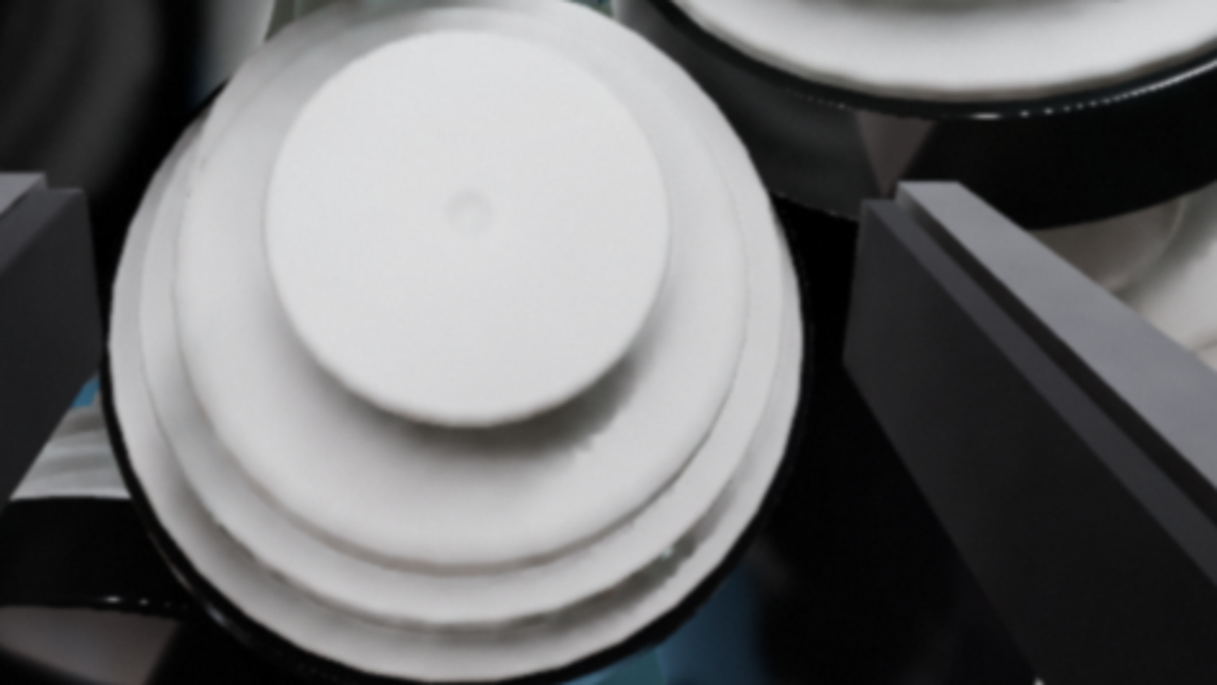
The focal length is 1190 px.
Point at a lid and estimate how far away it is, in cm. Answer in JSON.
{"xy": [395, 233], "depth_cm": 8.8}
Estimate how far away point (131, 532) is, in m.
0.146
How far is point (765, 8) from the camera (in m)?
0.108
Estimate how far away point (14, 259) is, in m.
0.065
